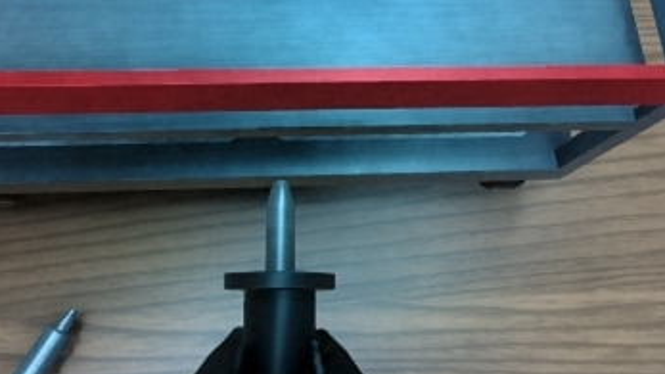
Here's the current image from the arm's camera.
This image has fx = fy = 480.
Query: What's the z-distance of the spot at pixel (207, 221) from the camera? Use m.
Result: Around 0.205 m
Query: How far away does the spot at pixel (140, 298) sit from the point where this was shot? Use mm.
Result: Around 192 mm
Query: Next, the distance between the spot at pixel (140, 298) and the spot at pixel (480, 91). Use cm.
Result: Around 15.1 cm
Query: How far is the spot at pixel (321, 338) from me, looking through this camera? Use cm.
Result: Around 8.6 cm
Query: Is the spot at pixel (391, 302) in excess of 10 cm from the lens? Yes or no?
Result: Yes
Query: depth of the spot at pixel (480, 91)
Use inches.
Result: Around 4.9 in
